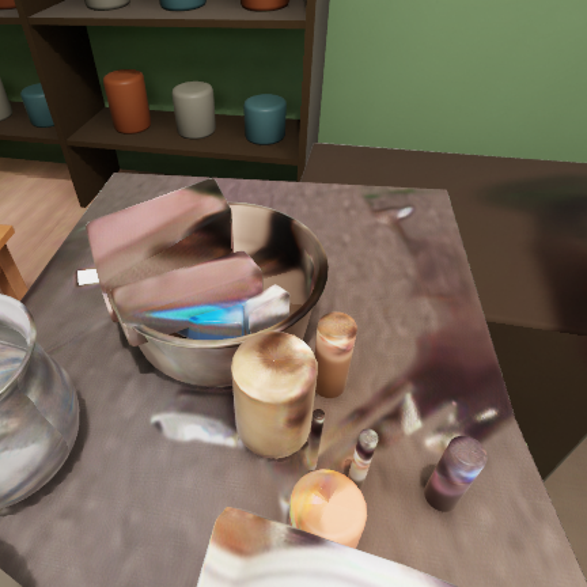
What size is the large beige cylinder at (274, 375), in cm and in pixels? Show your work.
Actual size ≈ 9.5 cm
Opposite edges: (274, 331), (274, 457)
Apparent size = 457 - 331 = 126 px
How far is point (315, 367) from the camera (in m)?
0.306
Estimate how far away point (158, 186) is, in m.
0.650
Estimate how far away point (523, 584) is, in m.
0.281
